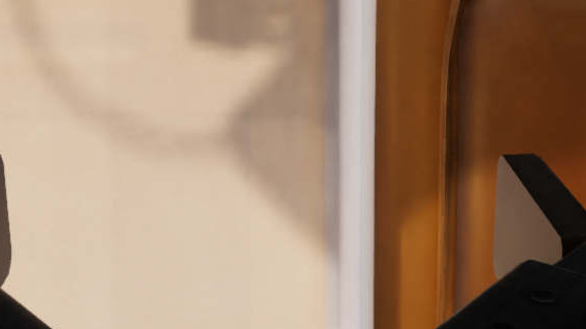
the spot at column 338, row 125 forward distance from tips along the gripper's axis = 240 mm
the spot at column 338, row 125 lateral offset from the fingertips = right by 34 mm
jaw tips to the spot at column 193, row 112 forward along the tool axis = 252 mm
left or right from the jaws to the spot at column 193, row 112 = left
